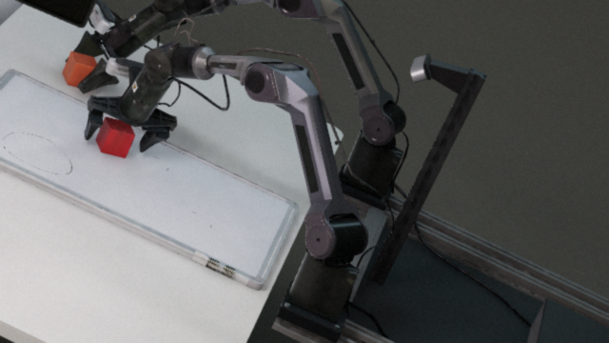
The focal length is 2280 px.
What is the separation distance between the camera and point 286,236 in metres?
4.142

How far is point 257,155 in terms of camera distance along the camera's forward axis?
441.8cm

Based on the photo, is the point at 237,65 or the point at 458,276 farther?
the point at 458,276

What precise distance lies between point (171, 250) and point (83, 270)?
23.9cm

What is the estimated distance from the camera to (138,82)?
3.964 m

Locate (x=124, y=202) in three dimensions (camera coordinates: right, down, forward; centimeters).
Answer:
(-31.2, 5.4, 394.0)

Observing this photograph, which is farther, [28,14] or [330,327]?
[28,14]

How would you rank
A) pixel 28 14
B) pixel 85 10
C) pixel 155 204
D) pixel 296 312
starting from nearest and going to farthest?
pixel 85 10 → pixel 296 312 → pixel 155 204 → pixel 28 14

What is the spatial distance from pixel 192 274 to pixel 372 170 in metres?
0.562

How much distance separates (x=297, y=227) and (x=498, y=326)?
1.362 feet

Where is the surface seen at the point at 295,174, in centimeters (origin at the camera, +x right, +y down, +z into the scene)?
(-1.8, 0.6, 441.4)

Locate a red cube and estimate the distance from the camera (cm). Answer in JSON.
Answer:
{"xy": [114, 131], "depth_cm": 406.1}

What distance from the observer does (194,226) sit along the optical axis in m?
3.971

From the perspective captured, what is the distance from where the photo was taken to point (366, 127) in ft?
13.900

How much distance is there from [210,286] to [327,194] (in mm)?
288

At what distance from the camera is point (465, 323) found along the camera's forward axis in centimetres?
404.6

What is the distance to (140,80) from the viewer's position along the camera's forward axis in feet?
12.986

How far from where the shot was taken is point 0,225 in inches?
146.05
